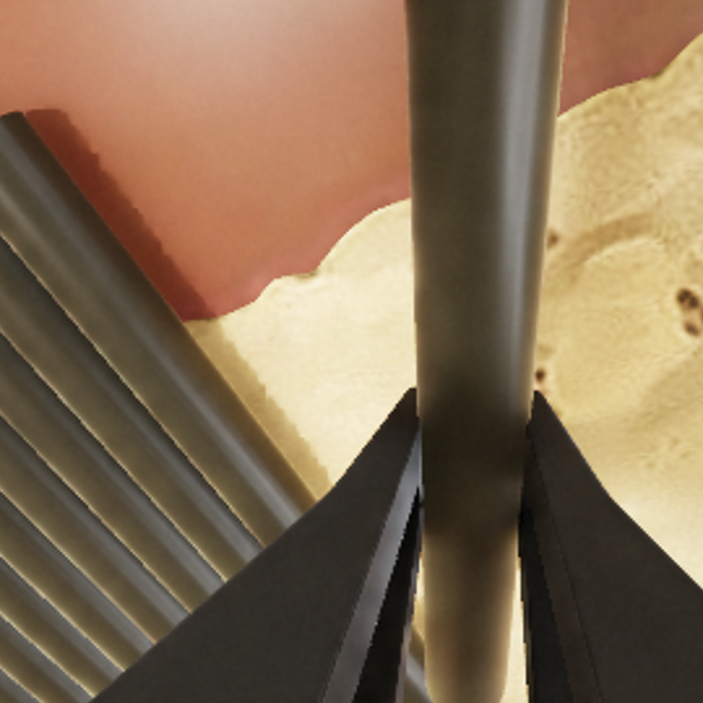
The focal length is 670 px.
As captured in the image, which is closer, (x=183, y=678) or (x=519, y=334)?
(x=183, y=678)

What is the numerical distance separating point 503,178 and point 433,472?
1.92 inches

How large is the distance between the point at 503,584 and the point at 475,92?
85 mm

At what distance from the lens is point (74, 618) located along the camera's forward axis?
21.1 centimetres

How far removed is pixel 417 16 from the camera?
0.059m

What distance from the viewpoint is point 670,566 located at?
0.062 metres

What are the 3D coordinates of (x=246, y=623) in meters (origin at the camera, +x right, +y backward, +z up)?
(-0.007, -0.062, -0.021)

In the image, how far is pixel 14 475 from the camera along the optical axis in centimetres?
18.6

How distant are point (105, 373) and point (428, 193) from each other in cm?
11.4

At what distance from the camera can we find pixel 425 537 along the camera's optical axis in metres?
0.113

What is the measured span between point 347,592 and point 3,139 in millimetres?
117

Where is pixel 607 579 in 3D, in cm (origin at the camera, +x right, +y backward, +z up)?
(2.4, -6.2, -2.1)

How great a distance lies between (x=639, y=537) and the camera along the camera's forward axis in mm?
67

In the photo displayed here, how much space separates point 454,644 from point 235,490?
6.8 centimetres

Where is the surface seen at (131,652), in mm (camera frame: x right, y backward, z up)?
(-54, -217, -78)

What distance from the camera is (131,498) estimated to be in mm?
186

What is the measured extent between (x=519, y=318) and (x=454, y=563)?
0.157 ft

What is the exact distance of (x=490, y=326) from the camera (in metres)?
0.078

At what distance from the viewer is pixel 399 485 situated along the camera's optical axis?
0.267 feet
